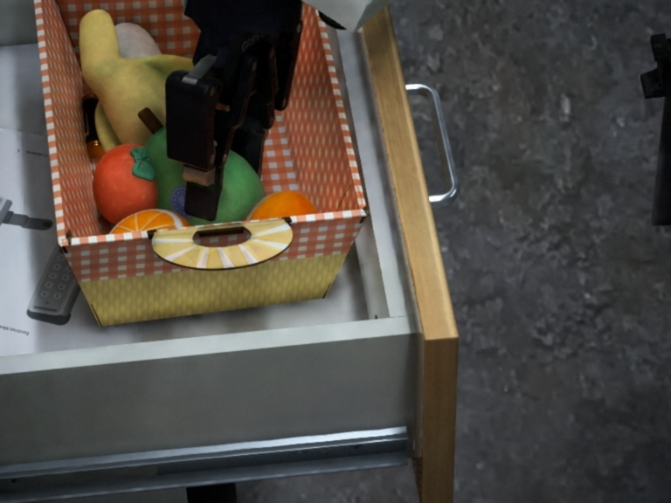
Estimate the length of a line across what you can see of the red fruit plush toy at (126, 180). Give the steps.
Physical size: about 4.2 cm
Endpoints: (93, 194), (154, 170)
Size in the image = sqrt((154 - 93)^2 + (194 - 170)^2) = 66 px
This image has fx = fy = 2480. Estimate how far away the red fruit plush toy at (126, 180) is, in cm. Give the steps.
Depth = focal length * physical size / size in the image = 2480 * 4.2 / 66 = 157.8 cm
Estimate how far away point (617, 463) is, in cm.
234.7
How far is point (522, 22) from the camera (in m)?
2.788
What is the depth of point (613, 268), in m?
2.523
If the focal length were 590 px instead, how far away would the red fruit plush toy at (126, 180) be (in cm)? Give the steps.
Depth = focal length * physical size / size in the image = 590 * 4.2 / 66 = 37.5 cm
